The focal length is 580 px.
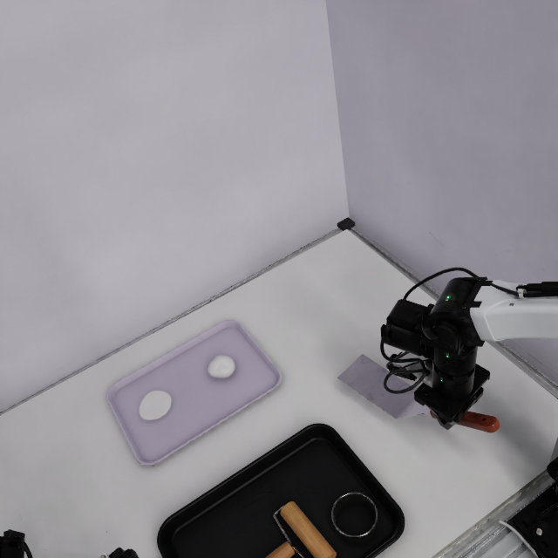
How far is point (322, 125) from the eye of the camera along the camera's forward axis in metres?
1.272

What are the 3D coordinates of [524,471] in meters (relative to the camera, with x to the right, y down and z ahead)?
(0.391, 0.307, 0.926)

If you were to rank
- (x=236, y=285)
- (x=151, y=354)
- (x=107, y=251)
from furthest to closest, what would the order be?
(x=236, y=285)
(x=151, y=354)
(x=107, y=251)

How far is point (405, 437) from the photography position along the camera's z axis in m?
1.003

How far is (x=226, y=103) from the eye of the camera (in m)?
1.115

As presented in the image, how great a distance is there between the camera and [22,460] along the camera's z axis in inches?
43.35

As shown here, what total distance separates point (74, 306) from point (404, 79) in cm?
77.2

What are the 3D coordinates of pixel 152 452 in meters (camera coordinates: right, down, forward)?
(-0.232, 0.317, 1.064)

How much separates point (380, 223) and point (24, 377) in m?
0.848

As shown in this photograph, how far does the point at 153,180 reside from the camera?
1.120 metres

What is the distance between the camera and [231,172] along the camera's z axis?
120.7cm

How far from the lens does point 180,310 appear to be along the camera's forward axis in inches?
52.62

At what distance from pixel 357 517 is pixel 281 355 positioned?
36.4 cm

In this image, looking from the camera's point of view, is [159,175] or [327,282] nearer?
[159,175]

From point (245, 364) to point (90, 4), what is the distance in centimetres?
69.5

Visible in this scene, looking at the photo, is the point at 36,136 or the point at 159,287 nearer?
the point at 36,136

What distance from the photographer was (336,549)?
88.7 cm
